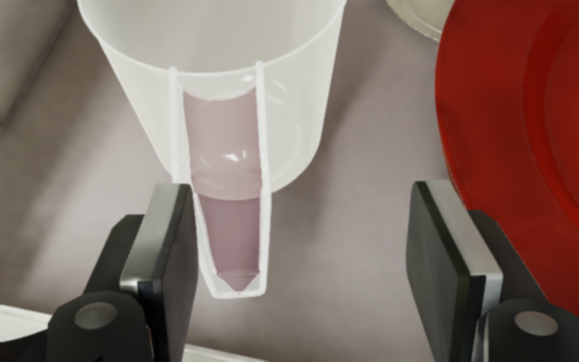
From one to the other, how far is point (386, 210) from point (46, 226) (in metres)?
0.13

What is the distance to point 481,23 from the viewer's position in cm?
25.8

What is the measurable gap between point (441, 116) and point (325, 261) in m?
0.07

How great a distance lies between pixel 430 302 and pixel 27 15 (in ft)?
0.77

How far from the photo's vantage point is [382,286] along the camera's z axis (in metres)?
0.23

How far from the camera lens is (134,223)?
115 millimetres

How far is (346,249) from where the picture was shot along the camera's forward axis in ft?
0.79

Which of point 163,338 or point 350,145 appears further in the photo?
point 350,145

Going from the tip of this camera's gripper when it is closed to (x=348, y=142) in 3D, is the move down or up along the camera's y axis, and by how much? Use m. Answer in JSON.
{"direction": "up", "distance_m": 0.022}

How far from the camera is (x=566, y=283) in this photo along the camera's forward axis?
20.1 centimetres

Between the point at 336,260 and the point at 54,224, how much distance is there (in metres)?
0.11

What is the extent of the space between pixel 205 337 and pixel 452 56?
138 millimetres

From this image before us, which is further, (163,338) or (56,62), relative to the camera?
(56,62)

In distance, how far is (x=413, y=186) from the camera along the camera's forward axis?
12.3cm

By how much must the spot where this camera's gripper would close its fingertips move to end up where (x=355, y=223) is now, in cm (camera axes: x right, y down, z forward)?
(2.2, 1.0, 11.6)

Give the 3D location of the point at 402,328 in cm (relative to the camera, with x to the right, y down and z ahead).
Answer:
(3.9, 5.1, 22.4)

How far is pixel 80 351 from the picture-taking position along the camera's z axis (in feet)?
0.26

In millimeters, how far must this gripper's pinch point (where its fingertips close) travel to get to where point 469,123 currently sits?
123

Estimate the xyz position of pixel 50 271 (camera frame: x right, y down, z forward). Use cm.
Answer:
(-8.8, 3.3, 23.9)

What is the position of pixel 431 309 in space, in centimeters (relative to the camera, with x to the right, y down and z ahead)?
(2.4, 2.2, 11.0)

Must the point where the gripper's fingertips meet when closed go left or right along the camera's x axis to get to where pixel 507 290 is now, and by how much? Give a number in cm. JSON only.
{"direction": "right", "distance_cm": 2.9}

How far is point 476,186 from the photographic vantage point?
0.714 feet

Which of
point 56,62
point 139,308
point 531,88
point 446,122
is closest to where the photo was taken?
point 139,308

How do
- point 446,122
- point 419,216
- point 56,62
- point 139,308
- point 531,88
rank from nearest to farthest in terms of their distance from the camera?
point 139,308
point 419,216
point 446,122
point 531,88
point 56,62

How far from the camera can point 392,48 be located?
11.54 inches

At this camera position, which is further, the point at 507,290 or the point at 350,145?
the point at 350,145

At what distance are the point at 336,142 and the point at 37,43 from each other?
5.58 inches
